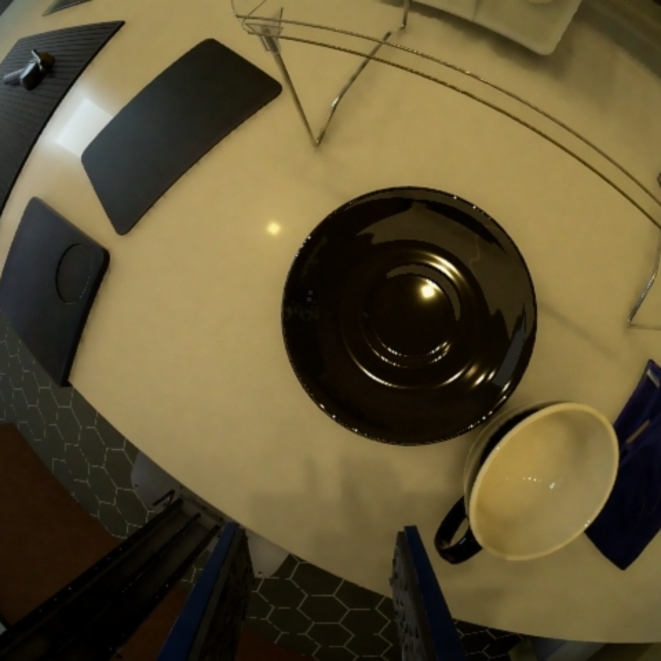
How do I get my jaws over to the dark rectangular slab near (x=55, y=249)? Need all three directions.
A. 28 centimetres to the right / 13 centimetres down / 18 centimetres forward
B. 28 centimetres to the left / 13 centimetres up / 18 centimetres forward
C. 28 centimetres to the left / 13 centimetres down / 18 centimetres forward
D. 28 centimetres to the right / 13 centimetres up / 18 centimetres forward
B
Across and up/down, how far is the dark rectangular mat near (x=204, y=88) from where the TCP is pointing?
A. 12 centimetres to the left / 28 centimetres up
B. 12 centimetres to the left / 28 centimetres down
C. 12 centimetres to the right / 28 centimetres down
D. 12 centimetres to the right / 28 centimetres up
A
Check whether the cup near (x=541, y=484) sits less than 42 centimetres away from the jaw tips.
A. No
B. Yes
B
